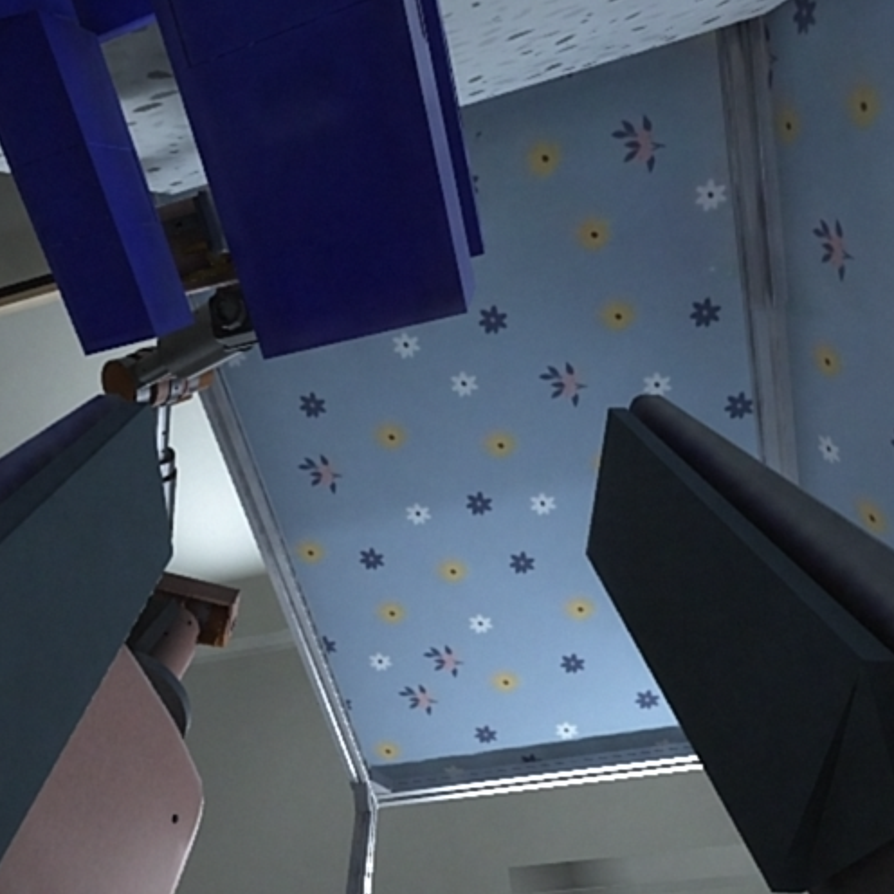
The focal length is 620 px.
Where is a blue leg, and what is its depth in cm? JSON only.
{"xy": [345, 42], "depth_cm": 7.3}
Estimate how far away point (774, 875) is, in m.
0.04
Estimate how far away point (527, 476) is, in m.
0.94
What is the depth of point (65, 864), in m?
0.48
